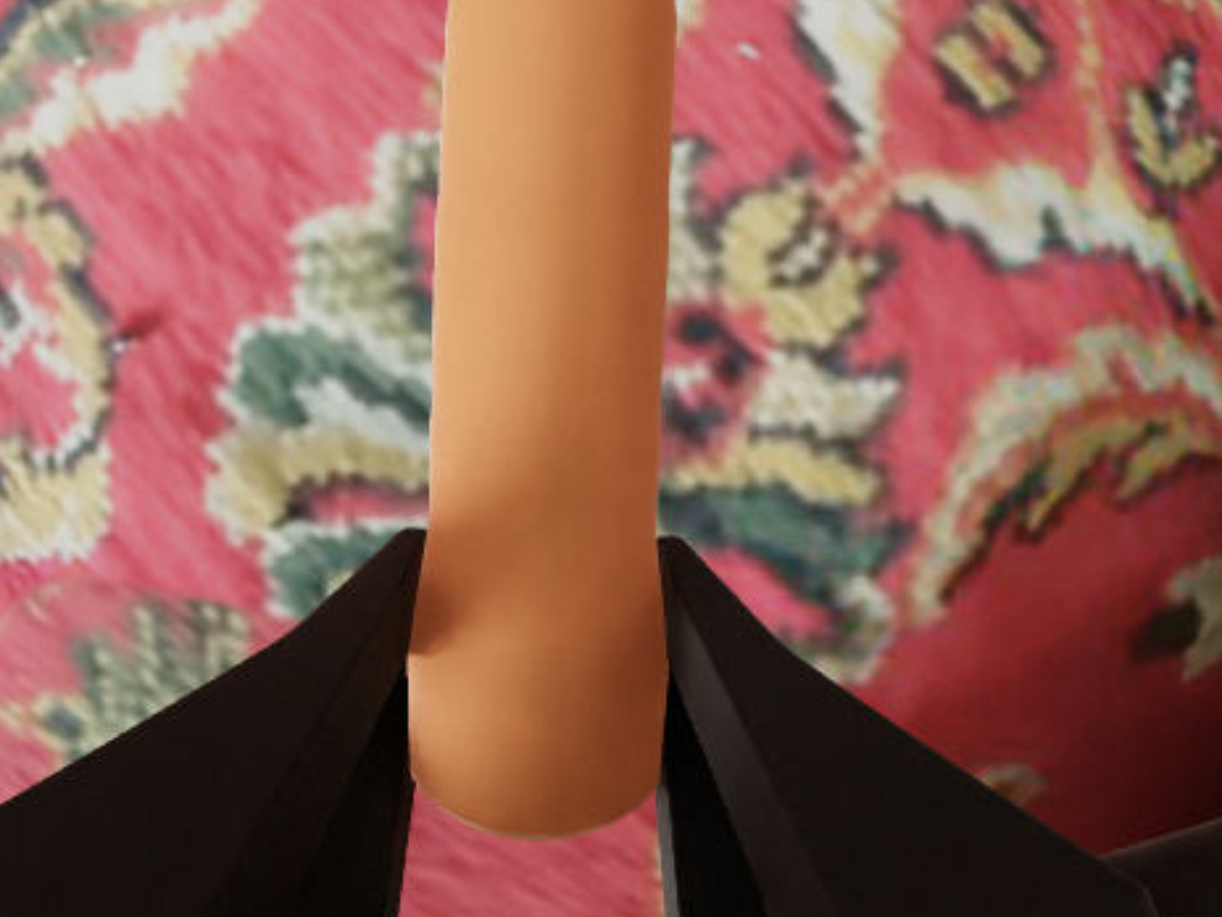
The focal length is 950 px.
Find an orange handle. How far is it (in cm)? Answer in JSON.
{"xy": [562, 177], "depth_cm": 8.5}
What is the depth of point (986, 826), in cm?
5.1
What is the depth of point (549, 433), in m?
0.087
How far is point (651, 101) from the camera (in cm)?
8.9
